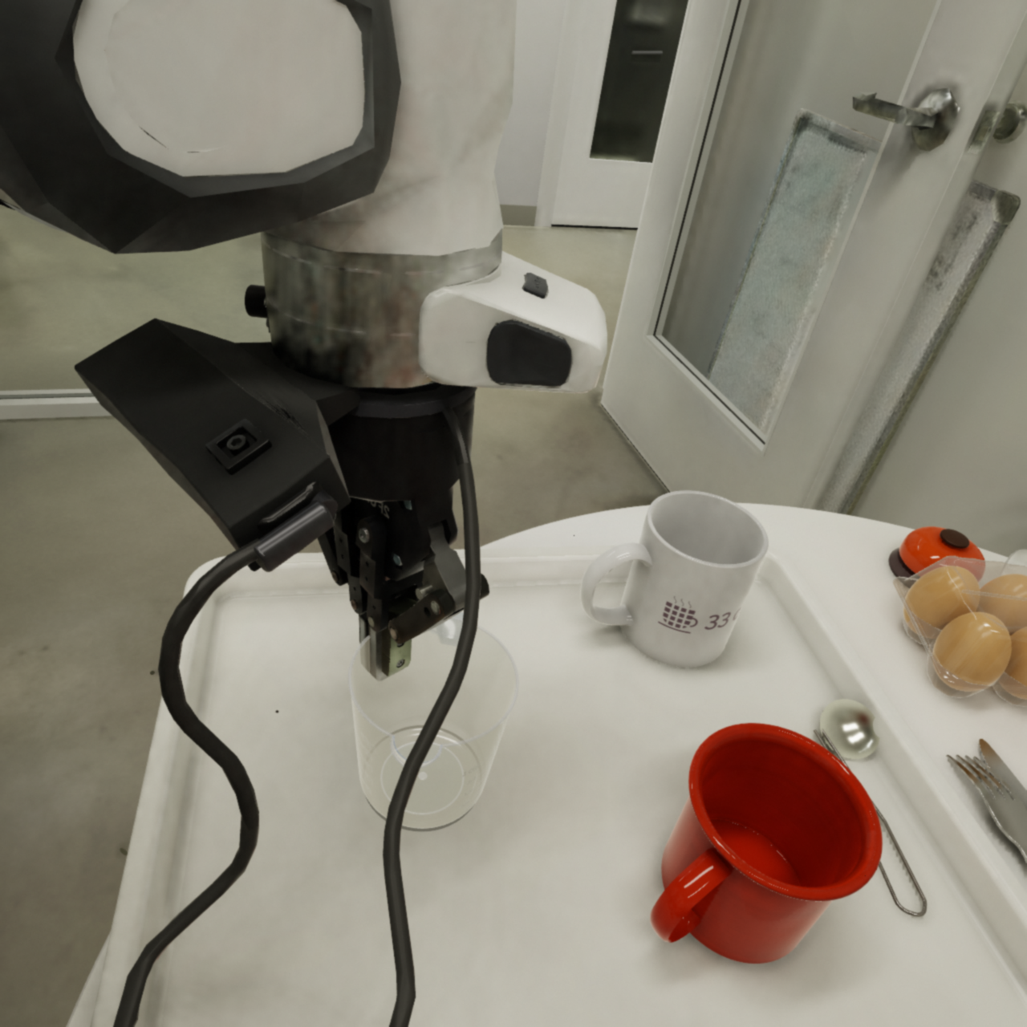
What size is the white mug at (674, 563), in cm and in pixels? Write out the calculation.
Real size ~ 12.0 cm
Edge pixels: (637, 649), (706, 492)
Size in pixels = sqrt((706 - 637)**2 + (649 - 492)**2) = 171 px
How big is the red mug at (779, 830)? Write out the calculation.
Real size ~ 11.3 cm
Edge pixels: (739, 961), (808, 738)
Size in pixels = sqrt((808 - 739)**2 + (961 - 738)**2) = 233 px
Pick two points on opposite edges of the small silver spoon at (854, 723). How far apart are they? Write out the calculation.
Real size ~ 3.7 cm
Edge pixels: (828, 746), (870, 711)
Size in pixels = sqrt((870 - 828)**2 + (746 - 711)**2) = 55 px
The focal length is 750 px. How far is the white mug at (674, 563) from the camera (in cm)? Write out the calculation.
Distance from the camera = focal length * real size / size in pixels = 750 * 12.0 / 171 = 52.6 cm
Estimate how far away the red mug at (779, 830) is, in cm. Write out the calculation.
Distance from the camera = focal length * real size / size in pixels = 750 * 11.3 / 233 = 36.4 cm
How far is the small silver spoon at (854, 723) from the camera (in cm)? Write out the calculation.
Distance from the camera = focal length * real size / size in pixels = 750 * 3.7 / 55 = 50.5 cm
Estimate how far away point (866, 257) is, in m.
1.313
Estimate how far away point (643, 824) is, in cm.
42.6
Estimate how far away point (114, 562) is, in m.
1.551
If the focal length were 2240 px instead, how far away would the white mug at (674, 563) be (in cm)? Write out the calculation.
Distance from the camera = focal length * real size / size in pixels = 2240 * 12.0 / 171 = 157.2 cm
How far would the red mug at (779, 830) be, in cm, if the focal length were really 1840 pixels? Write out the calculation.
Distance from the camera = focal length * real size / size in pixels = 1840 * 11.3 / 233 = 89.2 cm
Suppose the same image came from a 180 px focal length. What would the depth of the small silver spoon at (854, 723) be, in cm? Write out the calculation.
Distance from the camera = focal length * real size / size in pixels = 180 * 3.7 / 55 = 12.1 cm
